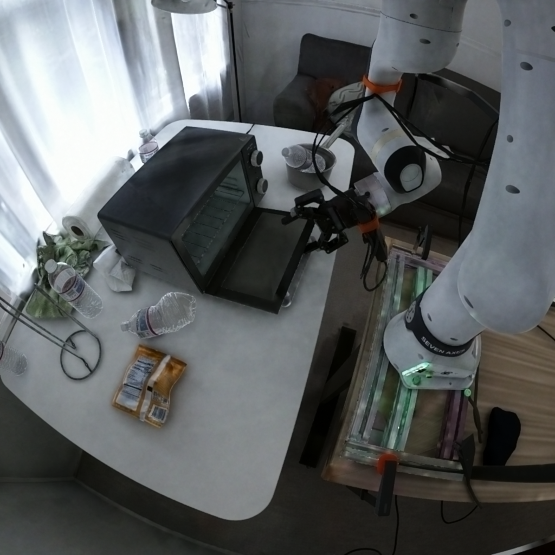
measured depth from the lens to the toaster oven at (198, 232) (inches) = 27.2
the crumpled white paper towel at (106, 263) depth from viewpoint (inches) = 24.4
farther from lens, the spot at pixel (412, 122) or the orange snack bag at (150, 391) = spot at pixel (412, 122)
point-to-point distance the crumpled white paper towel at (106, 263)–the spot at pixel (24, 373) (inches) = 14.9
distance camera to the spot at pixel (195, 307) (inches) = 24.5
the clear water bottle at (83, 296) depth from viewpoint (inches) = 20.9
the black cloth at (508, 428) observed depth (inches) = 16.5
